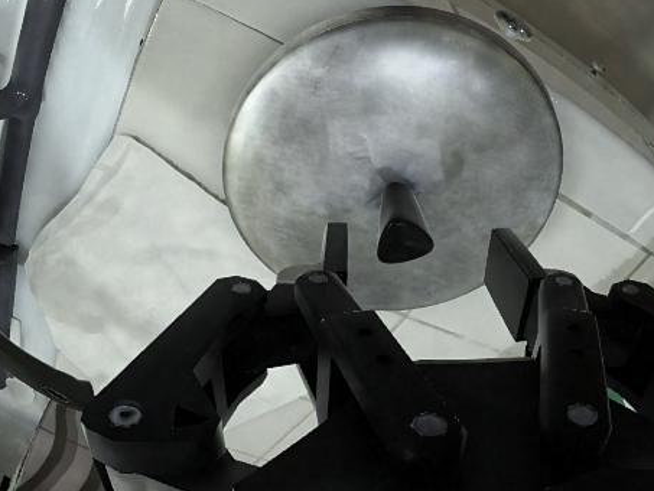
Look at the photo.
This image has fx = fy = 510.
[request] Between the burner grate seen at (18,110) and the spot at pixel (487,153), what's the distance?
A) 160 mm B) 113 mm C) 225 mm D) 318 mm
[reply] C
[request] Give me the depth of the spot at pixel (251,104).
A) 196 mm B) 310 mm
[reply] A
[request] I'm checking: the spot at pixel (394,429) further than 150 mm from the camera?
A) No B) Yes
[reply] A
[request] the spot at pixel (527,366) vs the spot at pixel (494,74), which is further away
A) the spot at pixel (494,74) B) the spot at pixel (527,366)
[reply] A
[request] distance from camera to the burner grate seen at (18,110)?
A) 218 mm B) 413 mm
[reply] A
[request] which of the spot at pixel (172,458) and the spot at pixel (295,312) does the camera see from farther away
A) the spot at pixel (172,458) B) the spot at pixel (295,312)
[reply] B
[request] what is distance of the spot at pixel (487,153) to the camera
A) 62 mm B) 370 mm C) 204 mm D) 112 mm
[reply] C
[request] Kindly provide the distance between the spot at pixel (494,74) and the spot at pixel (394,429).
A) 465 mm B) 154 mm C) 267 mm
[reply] B
